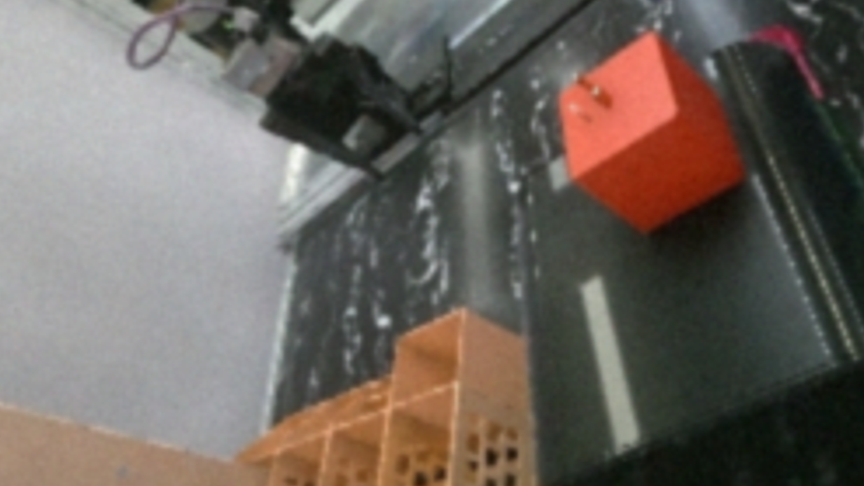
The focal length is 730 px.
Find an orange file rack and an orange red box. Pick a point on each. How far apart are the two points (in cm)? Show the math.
Orange file rack: at (445, 372), depth ≈ 66.3 cm
Orange red box: at (683, 155), depth ≈ 32.8 cm
Gap in the image plane ≈ 24.5 cm
Depth gap = 66.3 − 32.8 = 33.5 cm
Straight-line distance = √(gap in the image plane² + depth gap²) = √(24.5² + 33.5²) = 41.5 cm
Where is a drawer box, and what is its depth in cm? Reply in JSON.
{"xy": [757, 333], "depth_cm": 29.8}
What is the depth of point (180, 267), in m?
1.037
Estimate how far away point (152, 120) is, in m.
1.145
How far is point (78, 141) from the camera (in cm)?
102.6
